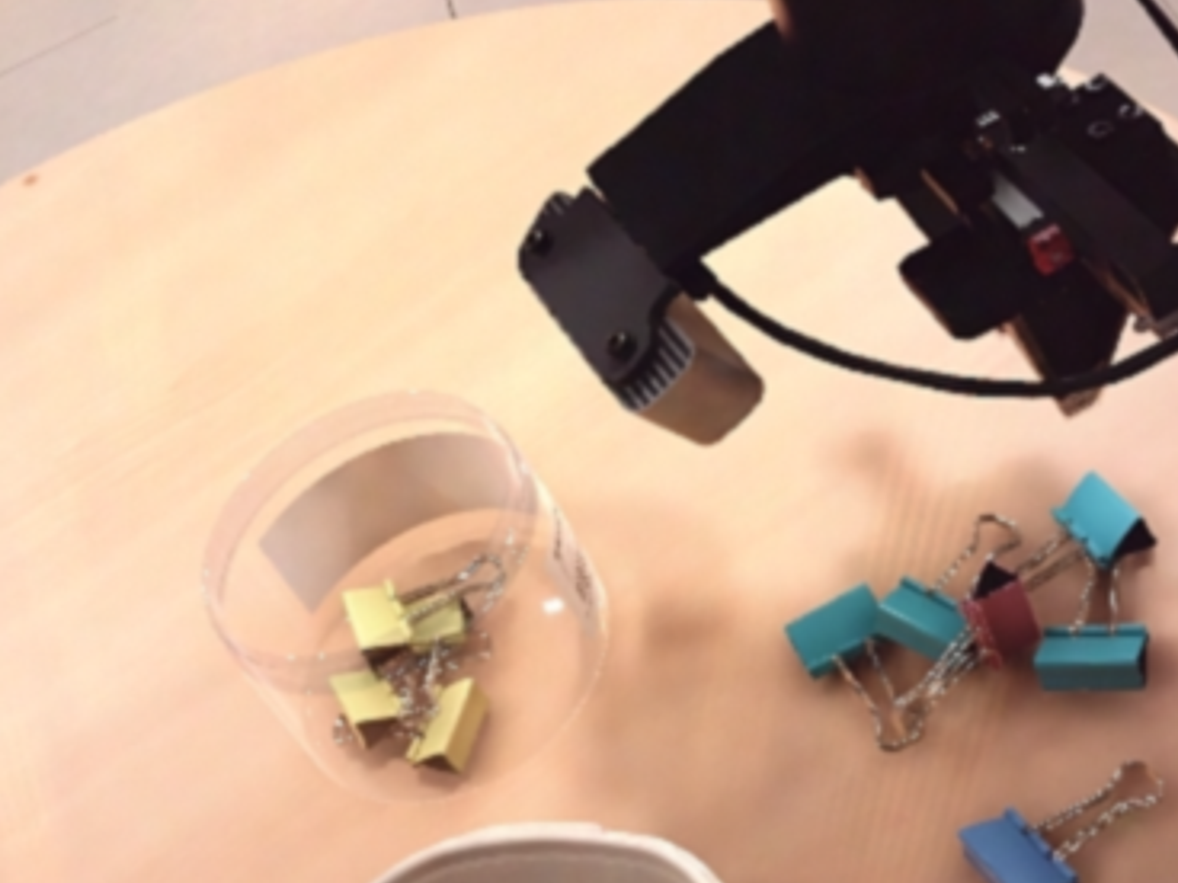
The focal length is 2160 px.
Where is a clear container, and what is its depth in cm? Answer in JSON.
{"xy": [452, 673], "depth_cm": 56.9}
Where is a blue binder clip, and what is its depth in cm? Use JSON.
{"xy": [1045, 871], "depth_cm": 50.5}
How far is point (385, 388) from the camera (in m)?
0.739
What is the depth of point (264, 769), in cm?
64.3
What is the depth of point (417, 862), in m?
0.525
